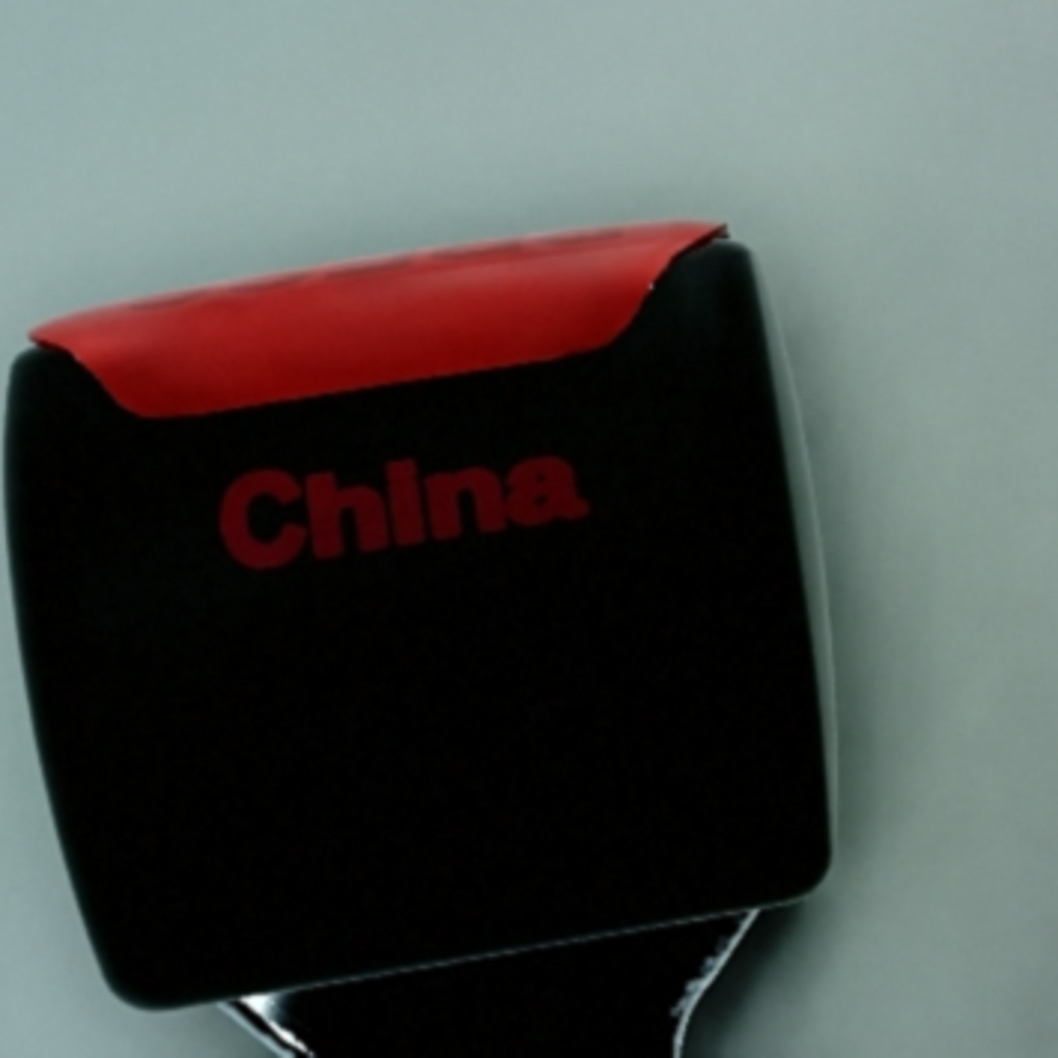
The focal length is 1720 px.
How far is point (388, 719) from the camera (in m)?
0.099
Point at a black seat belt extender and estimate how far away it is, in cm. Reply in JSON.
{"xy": [385, 639], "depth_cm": 9.9}
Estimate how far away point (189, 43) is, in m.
0.139
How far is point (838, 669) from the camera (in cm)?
13.0
